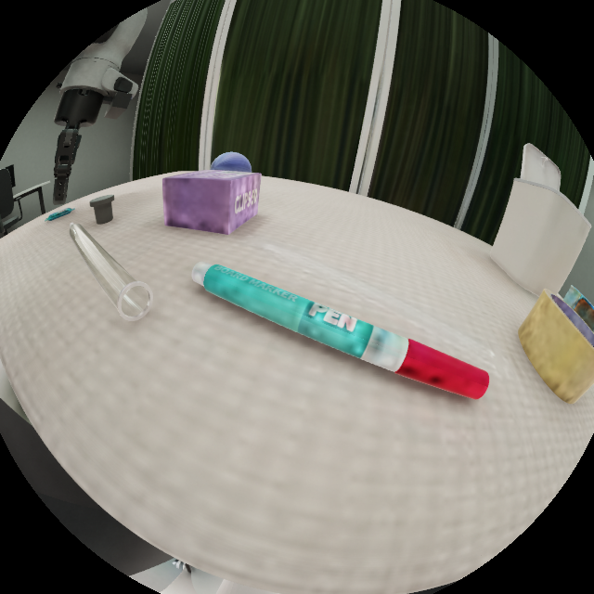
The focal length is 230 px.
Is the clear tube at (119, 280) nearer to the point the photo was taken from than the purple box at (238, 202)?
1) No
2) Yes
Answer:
2) Yes
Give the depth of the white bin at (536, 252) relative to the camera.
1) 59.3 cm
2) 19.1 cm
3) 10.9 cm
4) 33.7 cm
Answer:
2) 19.1 cm
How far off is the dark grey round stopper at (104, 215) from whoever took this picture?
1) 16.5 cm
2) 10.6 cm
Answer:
1) 16.5 cm
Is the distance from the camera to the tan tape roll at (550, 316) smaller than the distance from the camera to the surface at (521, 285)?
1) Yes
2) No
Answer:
1) Yes
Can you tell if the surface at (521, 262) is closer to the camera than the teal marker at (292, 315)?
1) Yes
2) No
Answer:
2) No
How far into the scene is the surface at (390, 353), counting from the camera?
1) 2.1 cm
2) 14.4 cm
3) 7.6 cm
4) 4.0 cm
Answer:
3) 7.6 cm
